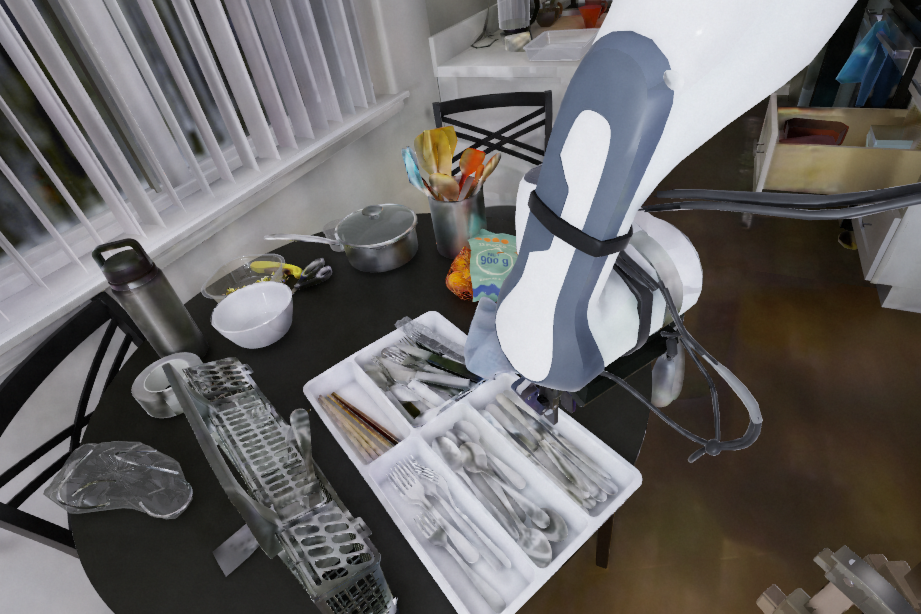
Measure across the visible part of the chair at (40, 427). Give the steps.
True span ~ 40.3 cm
Edge pixels: (9, 530), (76, 313)
Span in the image = sqrt((76 - 9)**2 + (530 - 313)**2) = 227 px
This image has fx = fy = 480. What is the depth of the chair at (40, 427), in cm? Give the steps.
Distance from the camera = focal length * true span / span in the image = 480 * 40.3 / 227 = 85.2 cm
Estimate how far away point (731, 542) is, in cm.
128.4
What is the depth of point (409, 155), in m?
1.032
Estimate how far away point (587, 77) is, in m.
0.246
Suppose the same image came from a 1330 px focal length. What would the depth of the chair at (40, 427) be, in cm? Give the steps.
Distance from the camera = focal length * true span / span in the image = 1330 * 40.3 / 227 = 236.1 cm
